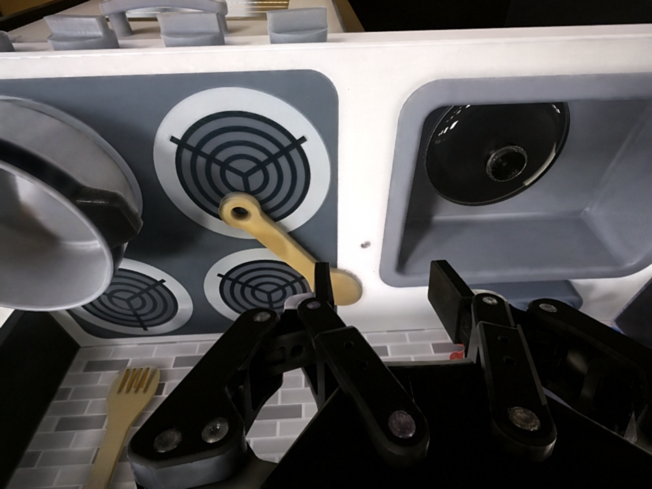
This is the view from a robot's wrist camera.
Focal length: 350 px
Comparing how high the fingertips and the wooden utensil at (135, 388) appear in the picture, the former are higher.
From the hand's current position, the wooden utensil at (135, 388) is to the left.
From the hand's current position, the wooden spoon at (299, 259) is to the left.
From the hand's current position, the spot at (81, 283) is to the left.
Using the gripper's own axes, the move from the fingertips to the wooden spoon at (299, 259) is 0.045 m to the left, 0.036 m down and 0.110 m forward.
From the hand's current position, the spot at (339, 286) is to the left.
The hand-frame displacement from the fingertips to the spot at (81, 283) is 0.196 m to the left, 0.036 m down and 0.070 m forward.
